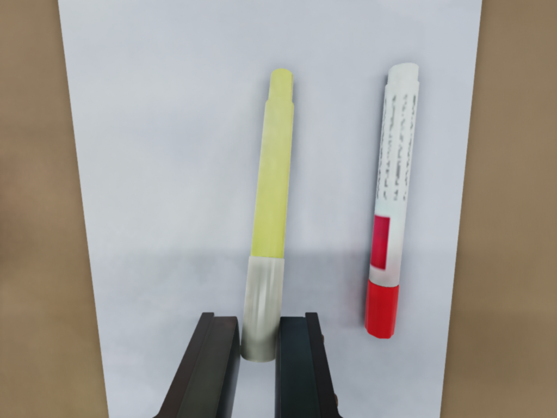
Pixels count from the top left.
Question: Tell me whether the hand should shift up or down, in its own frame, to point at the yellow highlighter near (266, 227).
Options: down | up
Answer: up

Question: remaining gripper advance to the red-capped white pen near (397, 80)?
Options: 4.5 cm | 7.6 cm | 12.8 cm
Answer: 4.5 cm

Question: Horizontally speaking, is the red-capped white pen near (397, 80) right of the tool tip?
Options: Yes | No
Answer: Yes

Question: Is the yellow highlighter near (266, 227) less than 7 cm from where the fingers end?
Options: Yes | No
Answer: Yes

